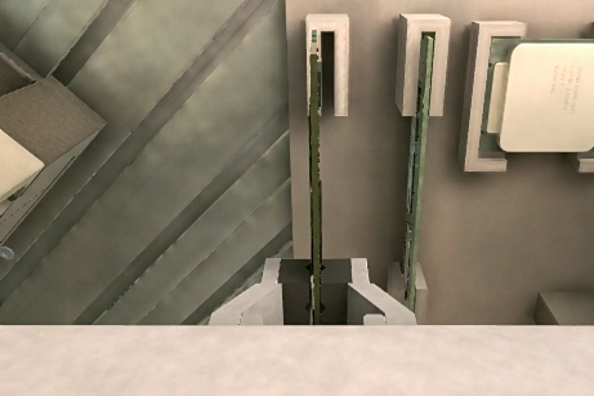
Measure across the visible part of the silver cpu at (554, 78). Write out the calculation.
Real size ≈ 4.4 cm
Edge pixels: (554, 38), (554, 151)
Apparent size = 151 - 38 = 113 px
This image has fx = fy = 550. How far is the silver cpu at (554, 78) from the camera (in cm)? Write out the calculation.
Depth = focal length · real size / apparent size = 550 · 4.4 / 113 = 21.4 cm
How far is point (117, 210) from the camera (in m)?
0.262
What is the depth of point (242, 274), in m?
0.290
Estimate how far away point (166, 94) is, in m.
0.251
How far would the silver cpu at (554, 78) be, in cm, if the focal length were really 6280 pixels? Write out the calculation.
Depth = focal length · real size / apparent size = 6280 · 4.4 / 113 = 244.5 cm
